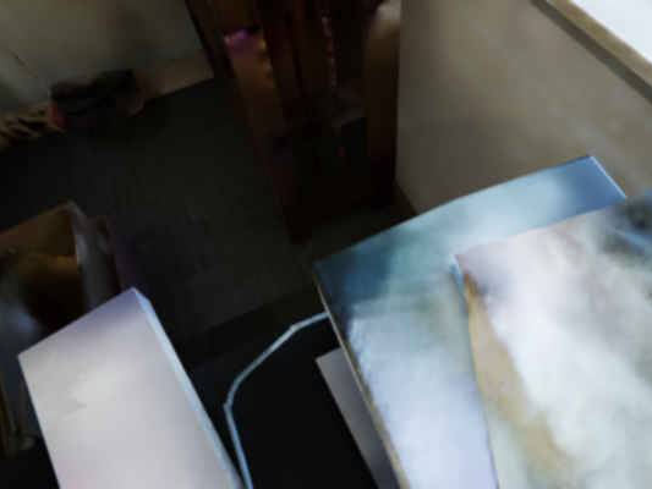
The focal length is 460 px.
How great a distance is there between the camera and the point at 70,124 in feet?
4.33

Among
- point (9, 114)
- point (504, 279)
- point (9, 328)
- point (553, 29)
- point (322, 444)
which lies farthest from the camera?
point (9, 114)

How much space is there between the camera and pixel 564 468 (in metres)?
0.21

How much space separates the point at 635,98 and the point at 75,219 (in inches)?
37.23

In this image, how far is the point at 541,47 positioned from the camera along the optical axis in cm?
49.3

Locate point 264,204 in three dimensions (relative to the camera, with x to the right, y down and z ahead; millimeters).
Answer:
(-169, -111, 1295)

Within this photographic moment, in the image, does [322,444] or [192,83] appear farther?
[192,83]

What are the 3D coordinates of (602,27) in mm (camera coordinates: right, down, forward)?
(238, -187, 382)

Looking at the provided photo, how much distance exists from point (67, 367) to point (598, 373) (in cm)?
31.4

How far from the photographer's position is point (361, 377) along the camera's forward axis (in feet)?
0.82

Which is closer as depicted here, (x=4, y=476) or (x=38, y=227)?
(x=4, y=476)

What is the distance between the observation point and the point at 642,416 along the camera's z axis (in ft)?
0.70

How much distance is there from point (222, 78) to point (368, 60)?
0.77m

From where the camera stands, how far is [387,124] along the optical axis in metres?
0.98

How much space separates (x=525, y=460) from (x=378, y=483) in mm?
88

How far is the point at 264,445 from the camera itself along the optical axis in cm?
28.8

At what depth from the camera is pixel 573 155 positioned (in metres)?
0.51
